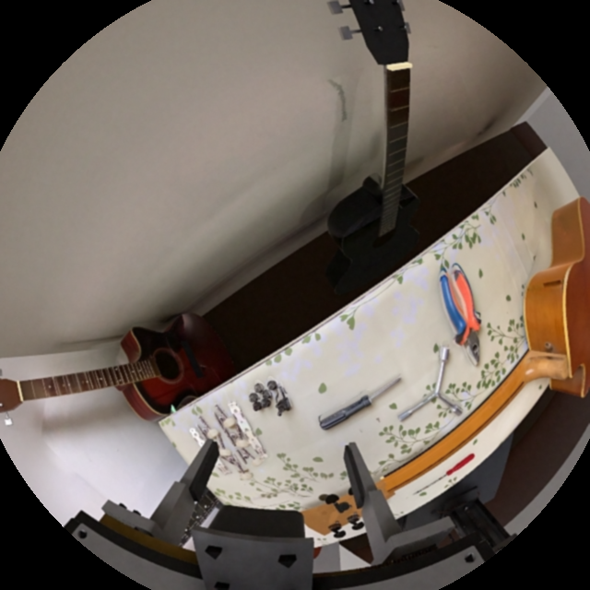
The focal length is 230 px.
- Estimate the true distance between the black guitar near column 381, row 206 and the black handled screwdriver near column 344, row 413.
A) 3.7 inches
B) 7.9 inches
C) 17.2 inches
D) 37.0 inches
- C
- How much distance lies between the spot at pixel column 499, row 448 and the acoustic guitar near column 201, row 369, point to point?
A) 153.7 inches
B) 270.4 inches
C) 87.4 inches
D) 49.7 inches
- D
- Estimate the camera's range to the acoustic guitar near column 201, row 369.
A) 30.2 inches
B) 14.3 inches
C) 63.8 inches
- A
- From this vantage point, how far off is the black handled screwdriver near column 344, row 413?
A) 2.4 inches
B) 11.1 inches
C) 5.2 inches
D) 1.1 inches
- B
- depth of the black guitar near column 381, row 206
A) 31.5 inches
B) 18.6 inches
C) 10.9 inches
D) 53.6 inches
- B
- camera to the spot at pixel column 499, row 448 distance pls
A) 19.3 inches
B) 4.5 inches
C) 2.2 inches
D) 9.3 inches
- A
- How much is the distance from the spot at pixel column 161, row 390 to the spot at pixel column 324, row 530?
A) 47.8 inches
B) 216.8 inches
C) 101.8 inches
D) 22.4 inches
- D
